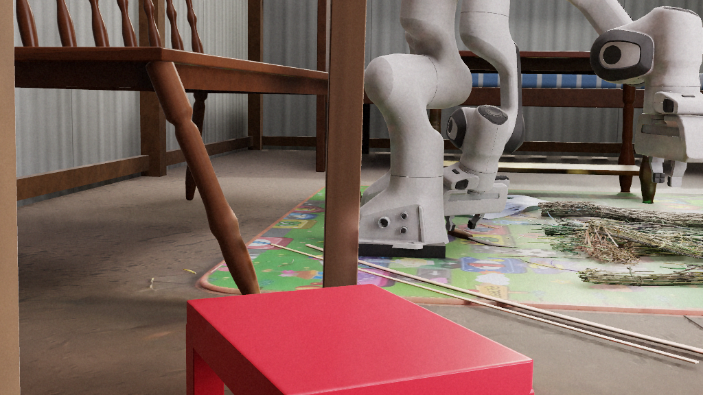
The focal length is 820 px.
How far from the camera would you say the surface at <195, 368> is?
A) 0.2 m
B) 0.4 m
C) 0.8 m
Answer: C
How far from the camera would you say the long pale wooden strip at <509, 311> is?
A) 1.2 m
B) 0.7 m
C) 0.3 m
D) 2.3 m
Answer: A
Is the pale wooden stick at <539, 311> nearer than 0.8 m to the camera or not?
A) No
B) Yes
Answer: A
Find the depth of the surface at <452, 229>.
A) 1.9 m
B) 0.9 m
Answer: A
